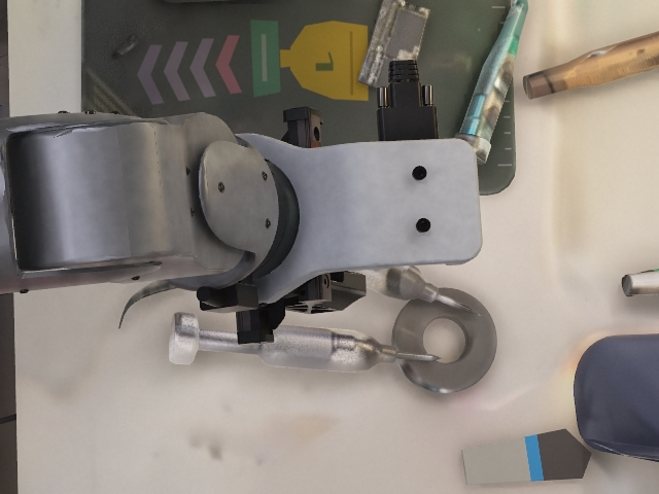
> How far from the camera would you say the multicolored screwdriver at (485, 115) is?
about 37.8 inches
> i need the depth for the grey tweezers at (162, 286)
about 36.8 inches
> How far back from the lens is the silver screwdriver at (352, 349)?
about 36.7 inches
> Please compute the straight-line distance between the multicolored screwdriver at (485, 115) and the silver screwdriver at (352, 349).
about 5.1 inches
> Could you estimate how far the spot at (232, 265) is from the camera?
about 28.5 inches
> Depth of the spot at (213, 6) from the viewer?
about 37.9 inches
